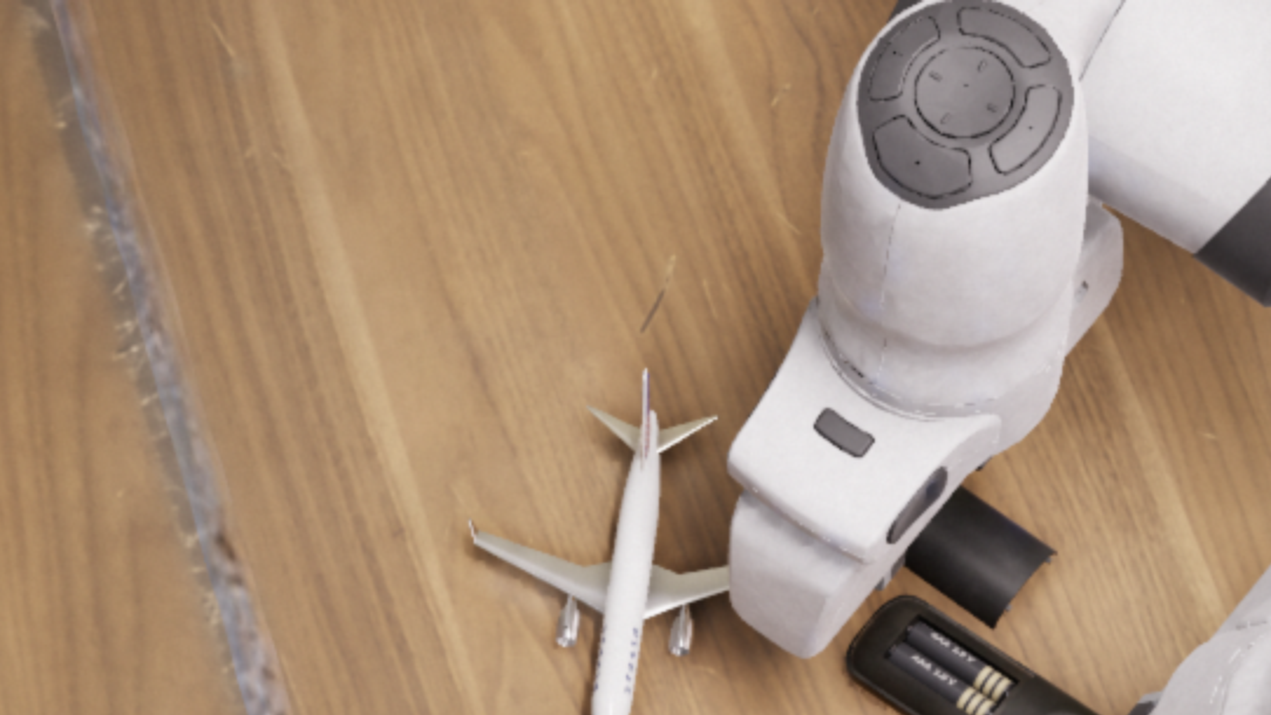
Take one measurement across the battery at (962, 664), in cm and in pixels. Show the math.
Actual size ≈ 4.5 cm
Opposite edges: (910, 630), (1008, 695)
Size in pixels = sqrt((1008 - 910)^2 + (695 - 630)^2) = 118 px
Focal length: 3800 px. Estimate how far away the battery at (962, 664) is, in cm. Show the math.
Depth = focal length * actual size / size in pixels = 3800 * 4.5 / 118 = 144.9 cm
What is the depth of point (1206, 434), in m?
1.485
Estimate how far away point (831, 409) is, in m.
1.311
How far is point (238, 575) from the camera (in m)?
1.467
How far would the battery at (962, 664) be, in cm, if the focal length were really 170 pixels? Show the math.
Depth = focal length * actual size / size in pixels = 170 * 4.5 / 118 = 6.5 cm
